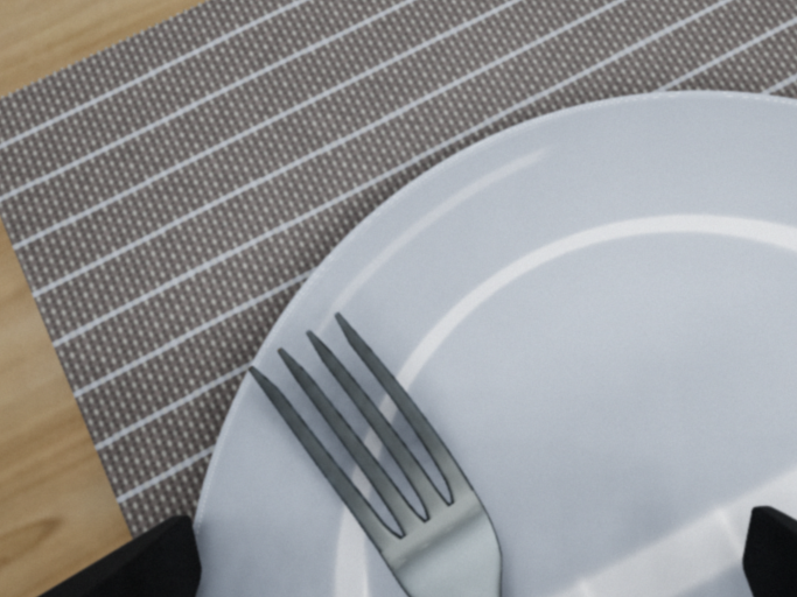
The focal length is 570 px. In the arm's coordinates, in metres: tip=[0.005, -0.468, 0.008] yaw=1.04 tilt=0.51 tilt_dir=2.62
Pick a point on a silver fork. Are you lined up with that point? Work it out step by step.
Silver fork: at (459, 561)
Going straight down, the gripper lands at: (470, 516)
Offset right in the image ≈ -0.002 m
Offset up in the image ≈ -0.008 m
Image right, in the arm's axes = (cos(yaw), sin(yaw)) = (cos(1.04), sin(1.04)) = (0.506, 0.862)
Image up, in the arm's axes = (-sin(yaw), cos(yaw)) = (-0.862, 0.506)
Move = offset right × image right + offset up × image up = -0.002 × (0.506, 0.862) + (-0.008) × (-0.862, 0.506) = (0.006, -0.006) m
Goal = tip + move = (0.005, -0.468) + (0.006, -0.006) = (0.011, -0.474) m
Length of the move = √(0.006² + (-0.006)²) = 0.008 m
Lined up (within 0.02 m)? 0.008 < 0.02, so yes
